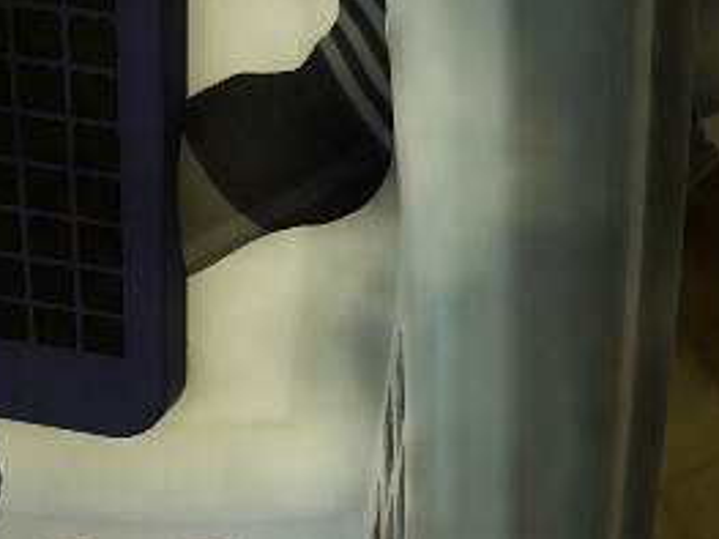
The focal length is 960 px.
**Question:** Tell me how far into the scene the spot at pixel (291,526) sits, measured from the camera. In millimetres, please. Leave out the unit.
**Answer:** 418

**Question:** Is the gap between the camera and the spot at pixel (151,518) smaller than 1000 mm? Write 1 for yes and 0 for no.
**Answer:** 1

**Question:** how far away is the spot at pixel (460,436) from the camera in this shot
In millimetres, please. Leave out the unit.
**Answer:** 89

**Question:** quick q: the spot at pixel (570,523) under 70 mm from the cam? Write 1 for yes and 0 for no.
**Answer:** 0

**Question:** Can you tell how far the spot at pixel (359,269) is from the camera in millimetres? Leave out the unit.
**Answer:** 380

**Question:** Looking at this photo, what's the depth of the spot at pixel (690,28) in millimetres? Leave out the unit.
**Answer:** 91

